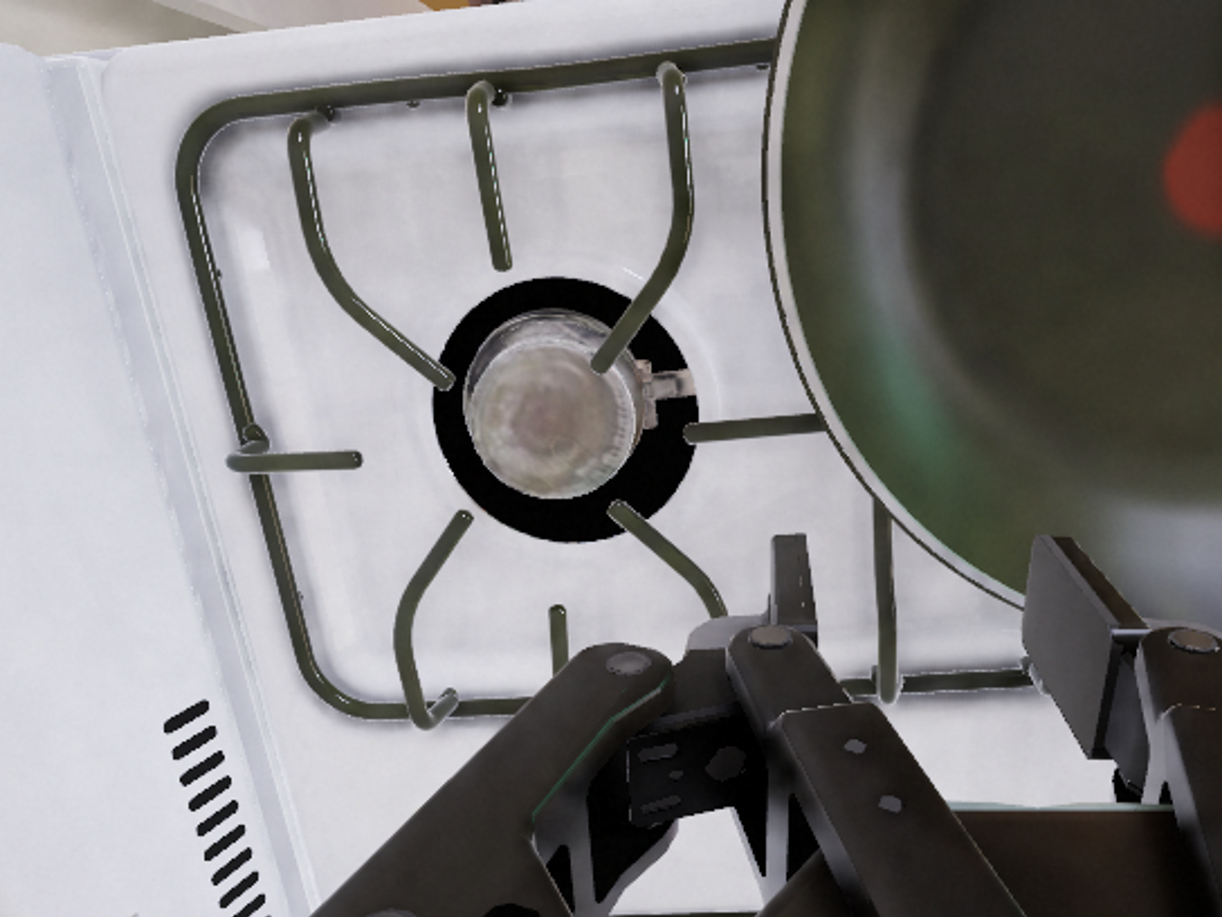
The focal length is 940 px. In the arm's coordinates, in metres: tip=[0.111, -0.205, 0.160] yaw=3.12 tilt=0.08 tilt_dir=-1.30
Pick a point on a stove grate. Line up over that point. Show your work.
Stove grate: at (722, 57)
Going straight down, the gripper lands at: (863, 452)
Offset right in the image ≈ -0.041 m
Offset up in the image ≈ 0.109 m
Image right, in the arm's axes = (cos(yaw), sin(yaw)) = (cos(3.12), sin(3.12)) = (-1.000, 0.022)
Image up, in the arm's axes = (-sin(yaw), cos(yaw)) = (-0.022, -1.000)
Move = offset right * image right + offset up * image up = -0.041 * (-1.000, 0.022) + 0.109 * (-0.022, -1.000) = (0.039, -0.110) m
Goal = tip + move = (0.111, -0.205) + (0.039, -0.110) = (0.150, -0.315) m
Length of the move = sqrt(0.039^2 + (-0.110)^2) = 0.117 m
Already lined up (within 0.02 m)? 0.117 >= 0.02, so no
